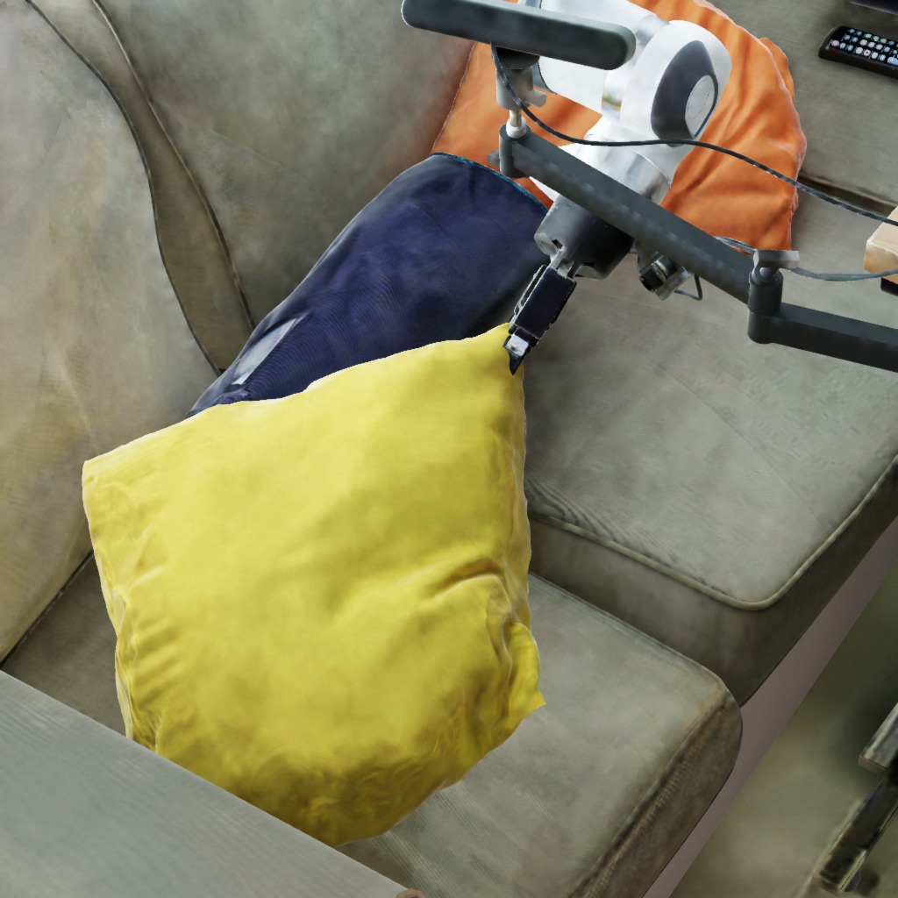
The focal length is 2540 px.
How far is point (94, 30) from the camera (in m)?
2.373
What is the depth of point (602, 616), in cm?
244.1
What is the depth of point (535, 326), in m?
2.179
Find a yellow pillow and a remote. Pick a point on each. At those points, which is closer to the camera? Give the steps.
Yellow pillow: at (395, 584), depth ≈ 205.9 cm
Remote: at (848, 50), depth ≈ 289.8 cm
Depths: 205.9 < 289.8
Answer: yellow pillow
